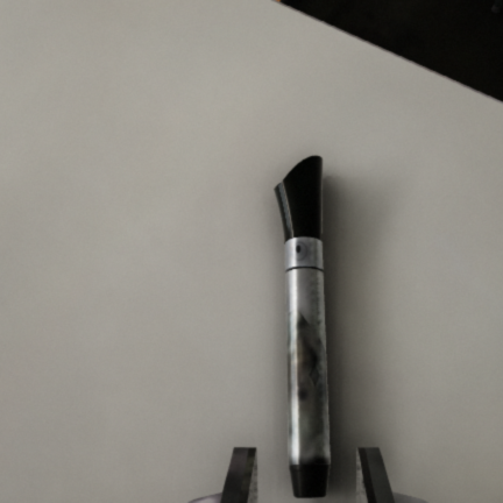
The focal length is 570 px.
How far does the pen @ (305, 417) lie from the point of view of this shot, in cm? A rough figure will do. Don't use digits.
Twenty-one centimetres.
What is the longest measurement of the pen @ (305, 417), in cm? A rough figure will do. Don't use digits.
Ten centimetres.
